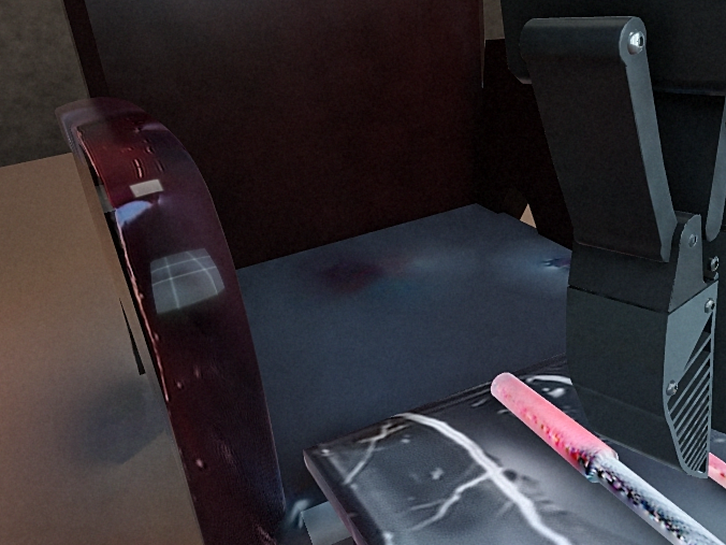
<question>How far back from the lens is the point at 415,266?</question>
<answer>Around 974 mm.</answer>
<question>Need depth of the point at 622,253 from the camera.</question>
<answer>Depth: 175 mm.</answer>
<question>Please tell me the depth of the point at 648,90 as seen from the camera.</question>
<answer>Around 147 mm.</answer>
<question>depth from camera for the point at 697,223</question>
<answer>Depth: 168 mm.</answer>
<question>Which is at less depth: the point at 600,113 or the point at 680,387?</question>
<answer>The point at 600,113 is closer to the camera.</answer>
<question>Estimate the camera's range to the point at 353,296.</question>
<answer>Looks like 916 mm.</answer>
